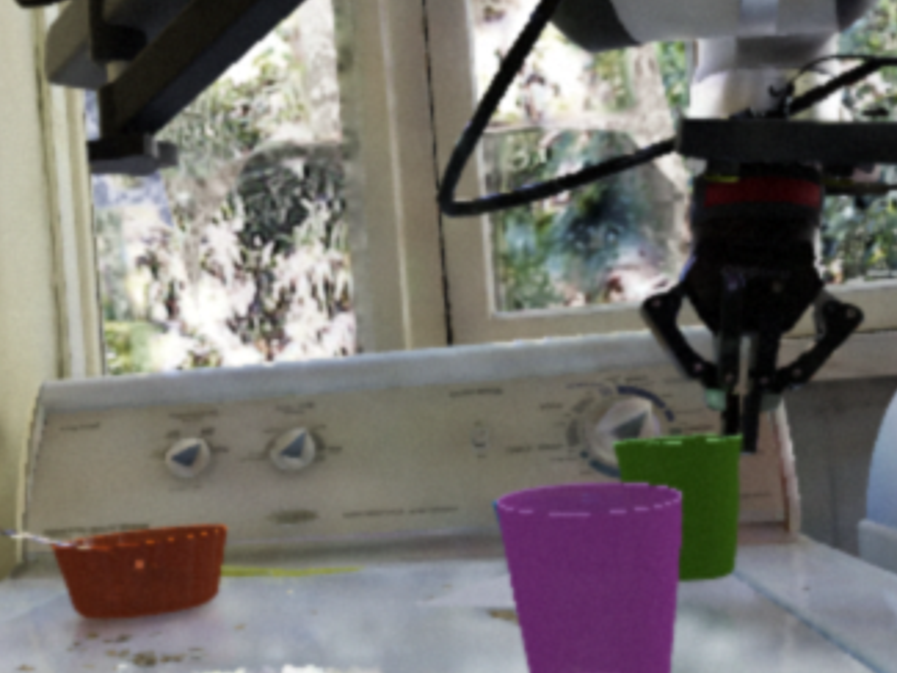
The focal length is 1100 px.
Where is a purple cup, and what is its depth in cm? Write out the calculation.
Location: (575, 646)
Edges: (514, 597), (675, 597)
Apparent size = 675 − 514 = 161 px
Physical size ≈ 6.4 cm
Depth = focal length × physical size / apparent size = 1100 × 6.4 / 161 = 43.7 cm
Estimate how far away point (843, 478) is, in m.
1.175
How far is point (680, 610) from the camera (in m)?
0.628
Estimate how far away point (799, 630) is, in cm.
57.5
